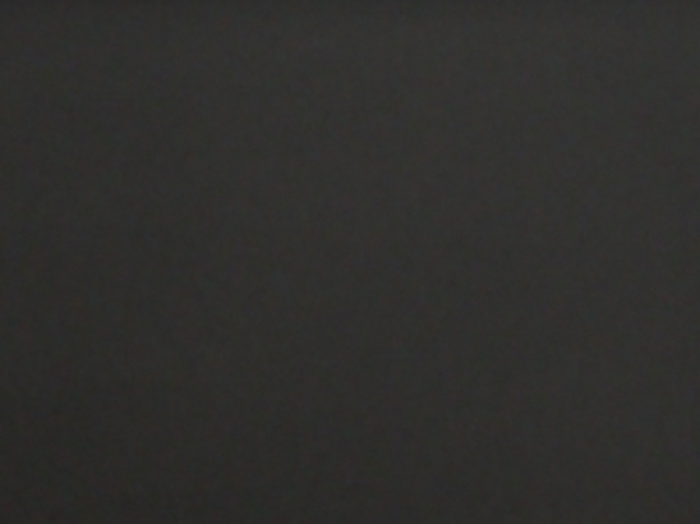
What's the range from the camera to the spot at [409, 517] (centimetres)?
About 6 cm.

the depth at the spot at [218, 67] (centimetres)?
About 5 cm.

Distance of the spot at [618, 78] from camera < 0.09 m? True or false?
True.

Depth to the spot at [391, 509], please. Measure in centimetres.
About 6 cm.

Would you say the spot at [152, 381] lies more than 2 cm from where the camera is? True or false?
True.

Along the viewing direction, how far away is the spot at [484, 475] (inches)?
About 2 in.

